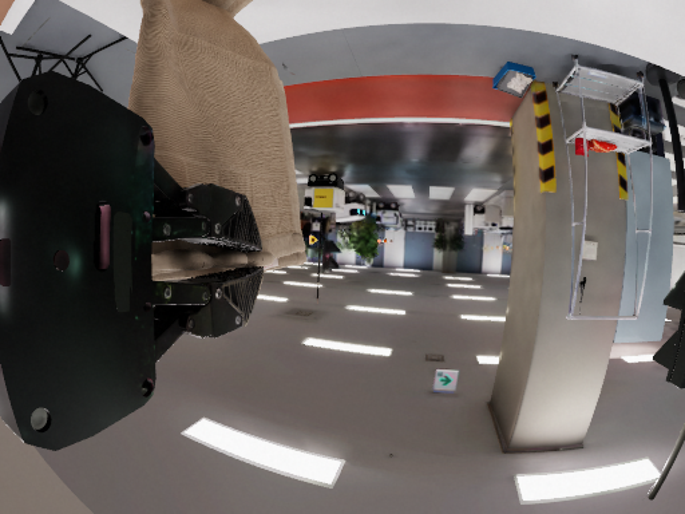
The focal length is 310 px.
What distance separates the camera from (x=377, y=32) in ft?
4.604

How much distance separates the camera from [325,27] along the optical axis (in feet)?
1.437

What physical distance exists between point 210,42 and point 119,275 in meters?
0.254

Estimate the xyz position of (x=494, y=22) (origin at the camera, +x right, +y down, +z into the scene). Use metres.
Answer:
(0.249, -0.385, 0.360)

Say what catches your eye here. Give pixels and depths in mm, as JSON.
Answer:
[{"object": "rack", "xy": [588, 133], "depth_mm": 1299}]

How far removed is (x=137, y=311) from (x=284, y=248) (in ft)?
0.611

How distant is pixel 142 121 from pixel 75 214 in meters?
0.033

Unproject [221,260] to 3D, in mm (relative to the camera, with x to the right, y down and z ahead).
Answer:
(-67, 2, 163)

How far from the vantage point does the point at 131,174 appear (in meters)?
0.065

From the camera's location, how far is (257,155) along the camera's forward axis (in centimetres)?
24.2

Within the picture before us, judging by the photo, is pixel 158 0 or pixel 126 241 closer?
pixel 126 241

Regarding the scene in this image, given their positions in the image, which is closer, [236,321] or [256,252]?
[236,321]

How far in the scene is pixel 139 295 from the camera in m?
0.069

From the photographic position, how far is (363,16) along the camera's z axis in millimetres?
404

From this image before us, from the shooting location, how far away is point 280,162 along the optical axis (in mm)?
264

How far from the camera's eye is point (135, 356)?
6.5cm

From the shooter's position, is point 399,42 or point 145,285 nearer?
point 145,285

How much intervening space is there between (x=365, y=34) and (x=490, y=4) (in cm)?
140.8
